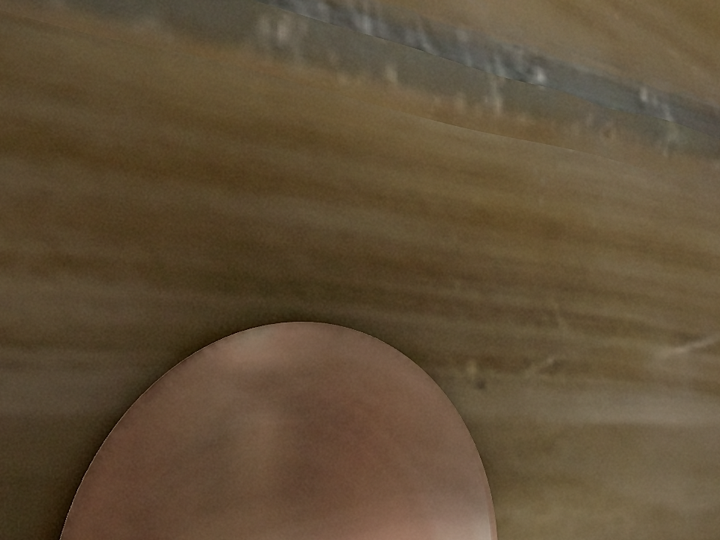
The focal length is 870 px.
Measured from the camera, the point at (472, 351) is 21.3 cm away.
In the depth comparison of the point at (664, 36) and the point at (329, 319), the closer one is the point at (329, 319).
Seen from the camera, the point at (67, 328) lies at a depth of 15.6 cm.
